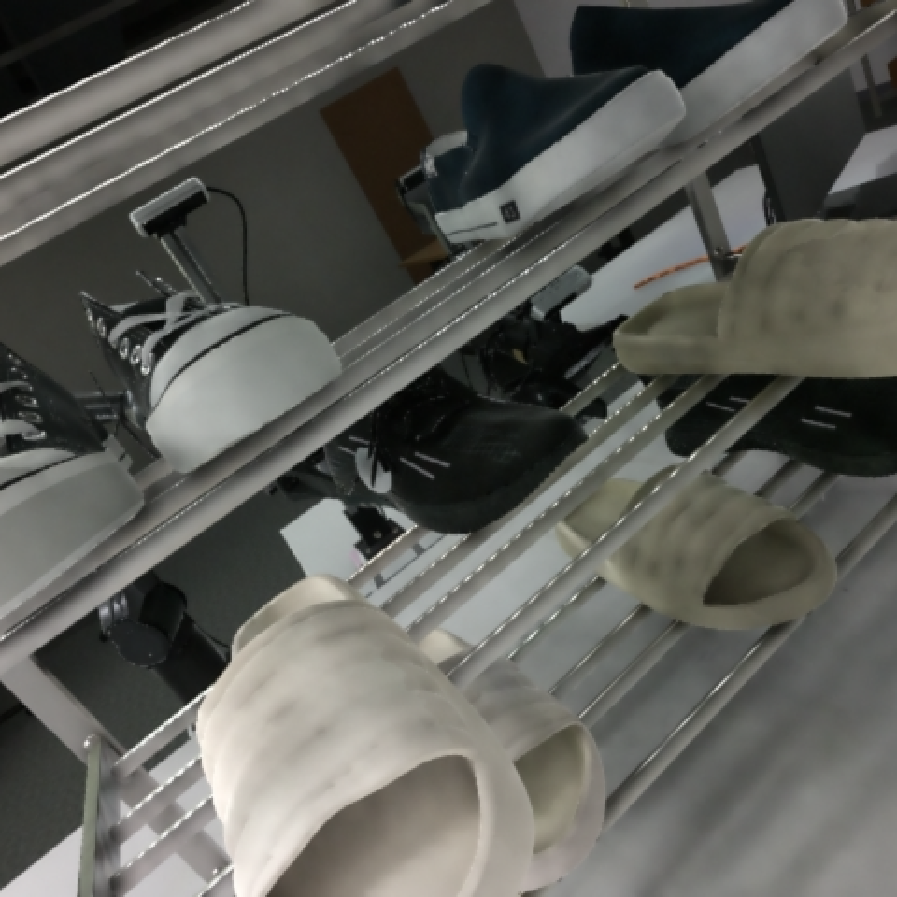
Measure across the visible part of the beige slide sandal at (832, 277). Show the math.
Real span ≈ 9.4 cm
Edge pixels: (831, 219), (834, 377)
Span in pixels = √((834 − 831)² + (377 − 219)²) = 158 px
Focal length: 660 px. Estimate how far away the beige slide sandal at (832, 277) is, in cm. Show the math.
Depth = focal length × real span ÷ span in pixels = 660 × 9.4 ÷ 158 = 39.3 cm
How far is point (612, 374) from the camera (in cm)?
53.0
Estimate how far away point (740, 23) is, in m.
0.34
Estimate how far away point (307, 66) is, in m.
0.34
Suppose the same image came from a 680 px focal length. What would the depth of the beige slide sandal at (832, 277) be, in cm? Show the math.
Depth = focal length × real span ÷ span in pixels = 680 × 9.4 ÷ 158 = 40.5 cm
